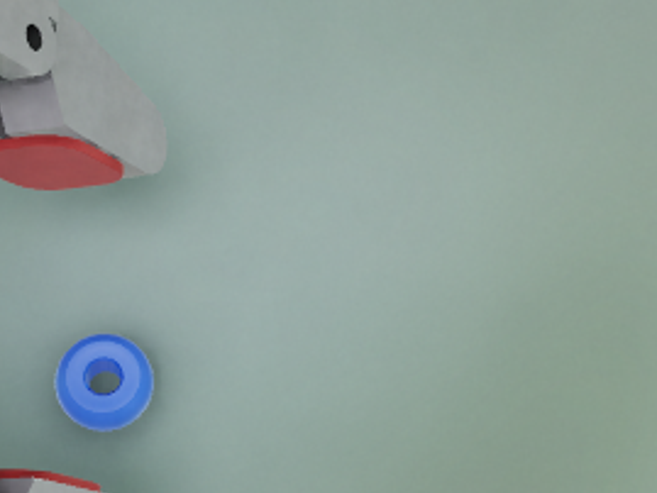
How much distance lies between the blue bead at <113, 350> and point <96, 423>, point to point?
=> ~22 mm
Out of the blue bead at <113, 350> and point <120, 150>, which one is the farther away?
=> The blue bead at <113, 350> sits farther back.
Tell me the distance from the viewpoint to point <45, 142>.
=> Looks like 306 mm.
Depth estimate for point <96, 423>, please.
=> 390 mm.
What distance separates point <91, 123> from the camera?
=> 311 mm, roughly.
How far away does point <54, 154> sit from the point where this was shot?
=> Maybe 313 mm.
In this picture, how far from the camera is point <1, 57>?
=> 282 mm.
